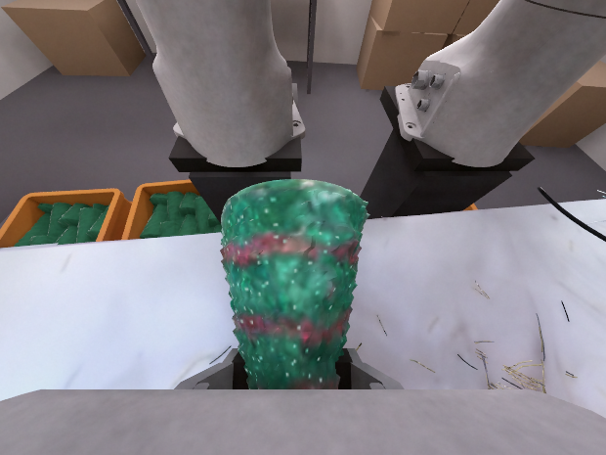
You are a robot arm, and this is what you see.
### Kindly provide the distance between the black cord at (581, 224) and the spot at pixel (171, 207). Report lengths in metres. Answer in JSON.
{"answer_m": 1.05}

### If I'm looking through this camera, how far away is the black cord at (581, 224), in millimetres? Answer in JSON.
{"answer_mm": 172}

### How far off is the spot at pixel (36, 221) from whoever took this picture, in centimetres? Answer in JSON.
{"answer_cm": 76}

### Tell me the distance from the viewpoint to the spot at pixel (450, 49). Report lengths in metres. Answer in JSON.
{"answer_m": 0.24}

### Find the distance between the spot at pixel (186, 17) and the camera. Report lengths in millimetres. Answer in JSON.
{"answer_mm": 133}

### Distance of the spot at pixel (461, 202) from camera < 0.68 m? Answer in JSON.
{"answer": true}

